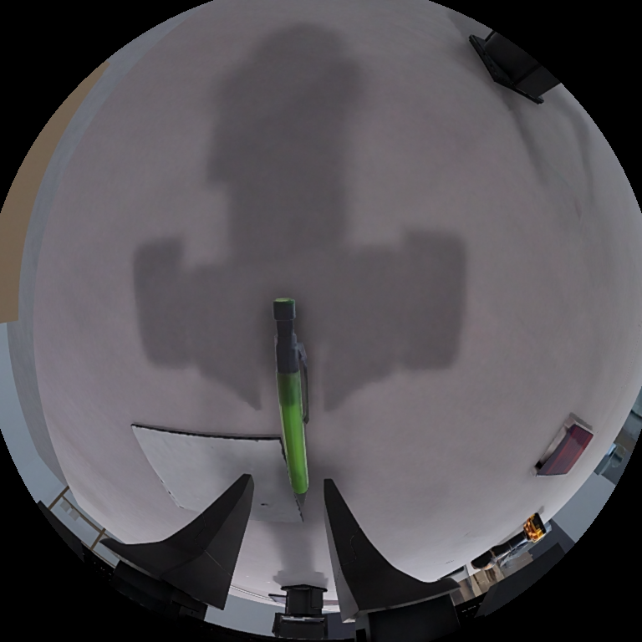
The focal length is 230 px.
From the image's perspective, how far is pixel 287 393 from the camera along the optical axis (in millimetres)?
111

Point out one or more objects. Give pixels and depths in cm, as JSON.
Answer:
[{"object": "green pencil", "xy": [283, 360], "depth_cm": 10.8}, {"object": "smartphone", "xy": [537, 472], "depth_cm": 14.6}]

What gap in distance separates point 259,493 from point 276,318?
0.143 meters

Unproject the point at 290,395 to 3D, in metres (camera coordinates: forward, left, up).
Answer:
(0.111, 0.015, -0.037)

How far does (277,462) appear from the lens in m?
0.134

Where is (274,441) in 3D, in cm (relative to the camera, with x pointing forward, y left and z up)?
(12.9, 2.9, -7.5)

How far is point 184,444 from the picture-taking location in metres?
0.132

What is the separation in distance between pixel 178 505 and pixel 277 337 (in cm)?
22.7

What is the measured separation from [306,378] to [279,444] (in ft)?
0.177

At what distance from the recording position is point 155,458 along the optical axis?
0.138 metres

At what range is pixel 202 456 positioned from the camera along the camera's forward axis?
0.134 meters

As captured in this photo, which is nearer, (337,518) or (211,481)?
(337,518)

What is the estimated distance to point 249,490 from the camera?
0.289 feet

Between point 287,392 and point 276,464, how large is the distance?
0.066 metres

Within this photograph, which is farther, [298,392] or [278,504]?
[278,504]

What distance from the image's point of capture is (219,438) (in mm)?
130

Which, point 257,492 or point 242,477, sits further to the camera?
point 257,492

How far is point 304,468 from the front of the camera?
0.125 m
